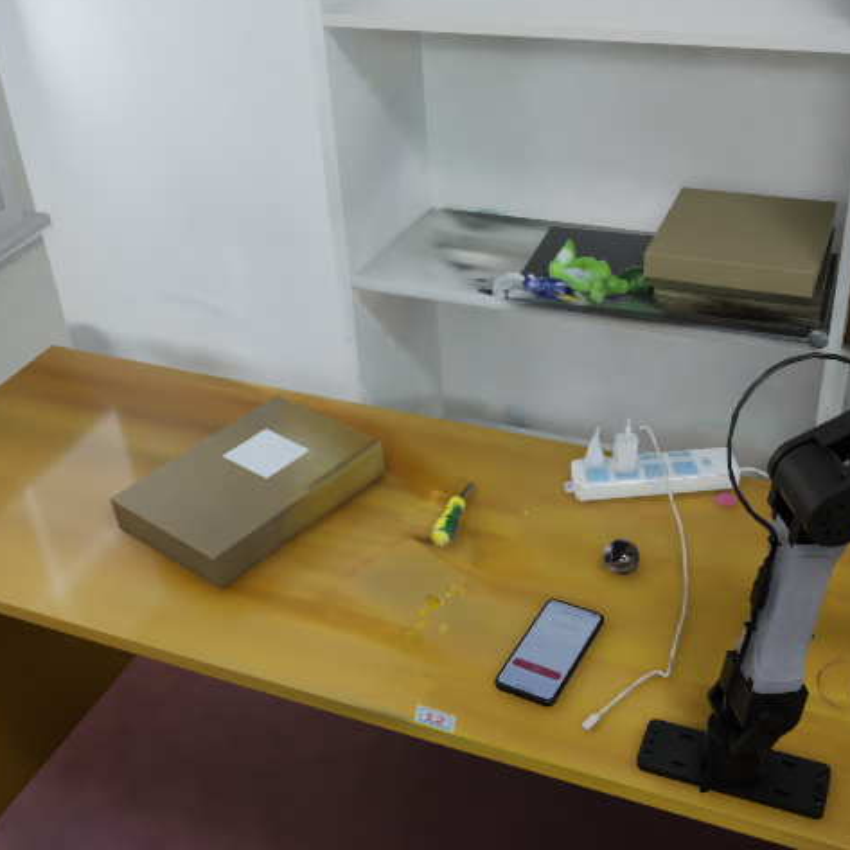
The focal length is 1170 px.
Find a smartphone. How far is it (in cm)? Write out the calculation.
Location: (545, 681)
Edge pixels: (524, 636), (576, 668)
Size in the image = √((576 - 524)² + (668 - 636)²) = 61 px
True size ≈ 7.9 cm
Depth = focal length × true size / size in the image = 1170 × 7.9 / 61 = 151.5 cm
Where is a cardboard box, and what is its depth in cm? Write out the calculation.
Location: (241, 477)
Edge pixels: (156, 550), (351, 427)
Size in the image = √((351 - 156)² + (550 - 427)²) = 231 px
True size ≈ 34.7 cm
Depth = focal length × true size / size in the image = 1170 × 34.7 / 231 = 175.8 cm
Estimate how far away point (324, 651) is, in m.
1.485
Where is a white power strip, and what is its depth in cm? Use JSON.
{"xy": [593, 484], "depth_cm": 168.5}
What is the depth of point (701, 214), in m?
1.716
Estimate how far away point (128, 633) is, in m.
1.538
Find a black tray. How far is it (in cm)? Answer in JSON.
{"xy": [644, 308], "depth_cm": 165.5}
